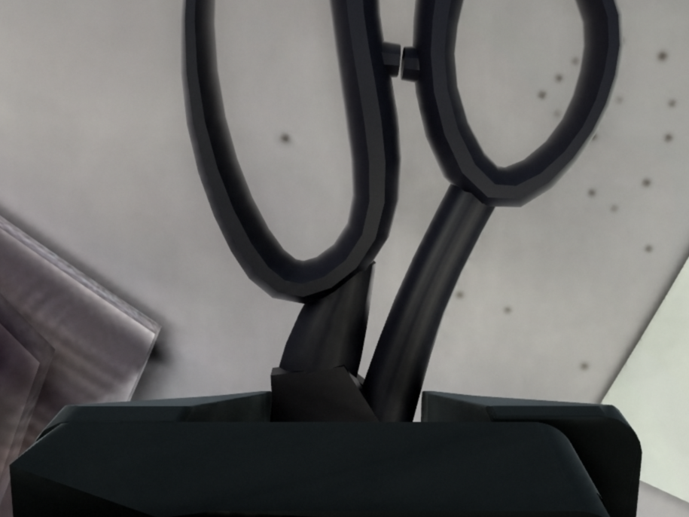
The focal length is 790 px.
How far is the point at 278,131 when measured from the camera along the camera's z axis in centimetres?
22.3

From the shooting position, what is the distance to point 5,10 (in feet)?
0.714

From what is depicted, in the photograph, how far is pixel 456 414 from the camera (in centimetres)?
13.1

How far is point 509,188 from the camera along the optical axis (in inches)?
6.22

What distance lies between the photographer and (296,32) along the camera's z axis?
0.217 metres

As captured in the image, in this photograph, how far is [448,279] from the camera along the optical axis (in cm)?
16.5

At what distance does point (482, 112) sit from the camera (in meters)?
0.220

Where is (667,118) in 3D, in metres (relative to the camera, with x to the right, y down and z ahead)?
(0.089, -0.039, 0.219)

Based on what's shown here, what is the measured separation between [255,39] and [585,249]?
11.0 cm

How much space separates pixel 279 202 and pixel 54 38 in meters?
0.075

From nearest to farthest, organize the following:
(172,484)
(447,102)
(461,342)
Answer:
1. (172,484)
2. (447,102)
3. (461,342)

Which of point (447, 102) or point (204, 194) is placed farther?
point (204, 194)

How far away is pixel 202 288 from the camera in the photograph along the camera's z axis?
233 millimetres

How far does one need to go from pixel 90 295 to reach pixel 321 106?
0.275 ft

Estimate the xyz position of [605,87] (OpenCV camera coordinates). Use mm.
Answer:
(51, -33, 153)

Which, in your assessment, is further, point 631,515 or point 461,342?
point 461,342

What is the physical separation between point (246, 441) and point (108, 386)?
14.2 centimetres
